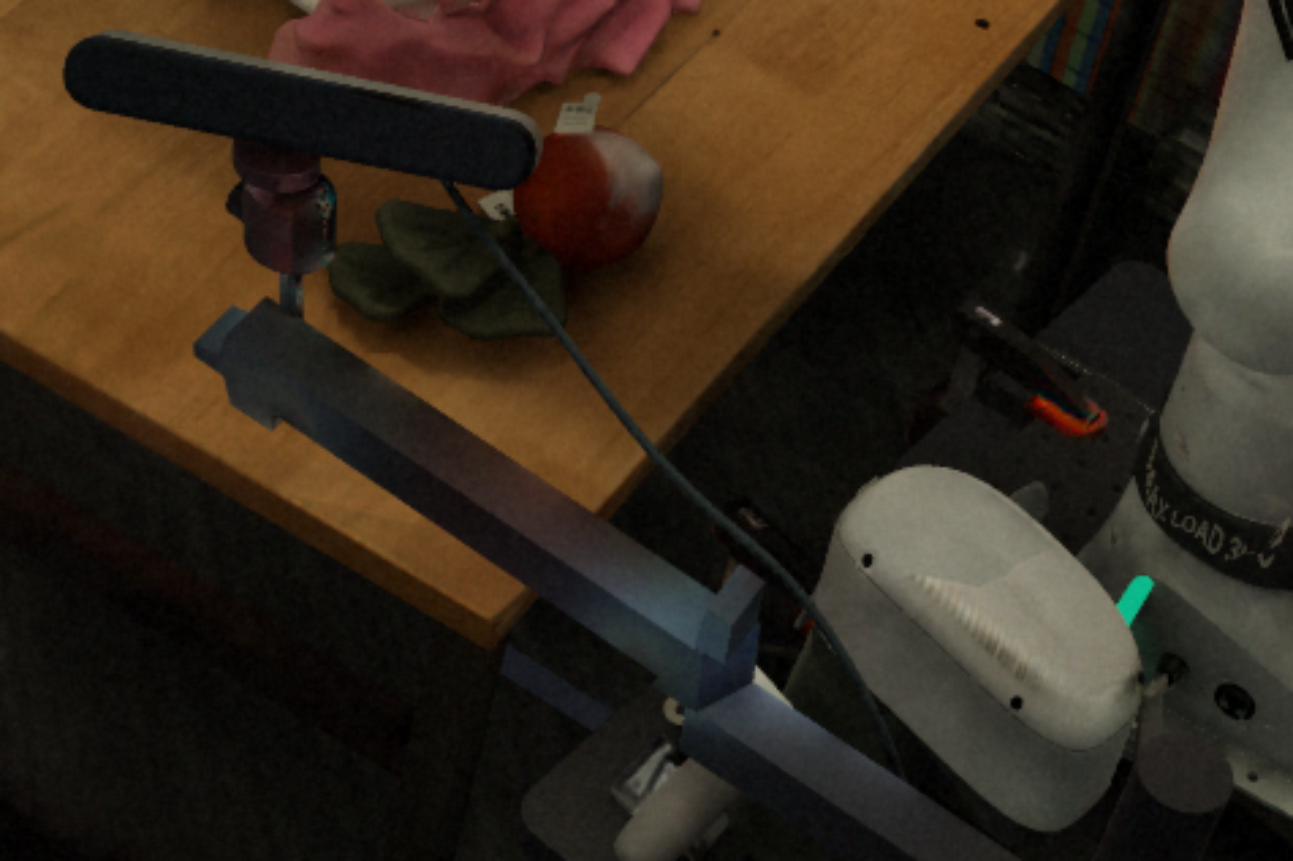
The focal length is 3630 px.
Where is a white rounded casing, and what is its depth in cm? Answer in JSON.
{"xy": [965, 598], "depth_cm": 170.9}
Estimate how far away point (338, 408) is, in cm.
138.0
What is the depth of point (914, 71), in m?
2.119
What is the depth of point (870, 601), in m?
1.726
